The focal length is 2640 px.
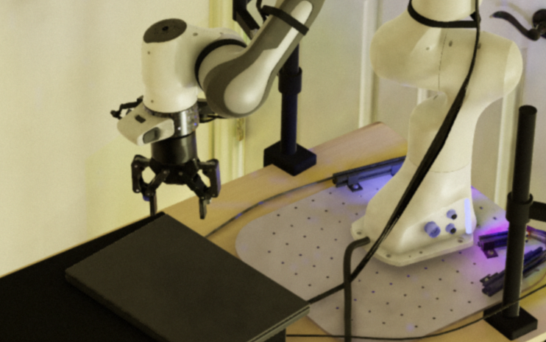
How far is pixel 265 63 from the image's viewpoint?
4130 millimetres

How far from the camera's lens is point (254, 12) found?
568.9cm

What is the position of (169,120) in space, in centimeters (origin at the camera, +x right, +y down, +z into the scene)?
(-16.4, -8.0, 421.0)

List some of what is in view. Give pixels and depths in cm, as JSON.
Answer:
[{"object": "laptop", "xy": [209, 325], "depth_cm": 421.6}]

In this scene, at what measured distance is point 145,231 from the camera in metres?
4.419

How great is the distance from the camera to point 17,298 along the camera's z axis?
4.299 m

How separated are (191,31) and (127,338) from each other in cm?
50.0

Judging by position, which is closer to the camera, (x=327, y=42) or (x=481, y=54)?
(x=481, y=54)

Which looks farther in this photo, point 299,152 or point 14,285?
point 299,152

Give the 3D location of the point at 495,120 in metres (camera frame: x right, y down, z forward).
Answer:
(0.456, -0.103, 5.410)

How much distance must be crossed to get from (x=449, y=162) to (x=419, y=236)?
140 mm

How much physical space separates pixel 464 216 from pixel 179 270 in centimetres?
53.1

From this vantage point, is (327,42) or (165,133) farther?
(327,42)

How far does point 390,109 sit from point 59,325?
4.942 ft

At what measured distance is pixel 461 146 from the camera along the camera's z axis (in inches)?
175.64

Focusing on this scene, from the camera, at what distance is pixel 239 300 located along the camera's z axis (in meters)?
4.270

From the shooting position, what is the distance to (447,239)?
454.3cm

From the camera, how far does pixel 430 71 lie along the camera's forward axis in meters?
4.370
